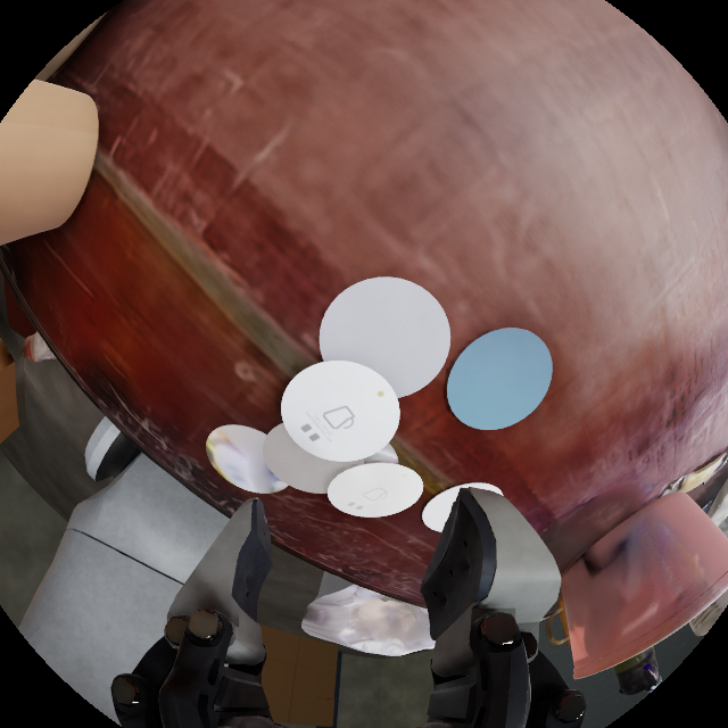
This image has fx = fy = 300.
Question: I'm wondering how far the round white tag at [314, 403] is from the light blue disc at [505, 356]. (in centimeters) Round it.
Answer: My estimate is 8 cm.

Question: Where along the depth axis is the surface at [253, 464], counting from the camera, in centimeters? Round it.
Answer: About 15 cm.

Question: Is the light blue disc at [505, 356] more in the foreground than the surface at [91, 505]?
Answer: Yes

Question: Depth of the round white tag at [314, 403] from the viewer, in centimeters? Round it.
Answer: Looks like 13 cm.

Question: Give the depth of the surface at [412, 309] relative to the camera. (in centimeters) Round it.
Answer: I'd estimate 11 cm.

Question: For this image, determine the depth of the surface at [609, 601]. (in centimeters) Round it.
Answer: About 14 cm from the camera.

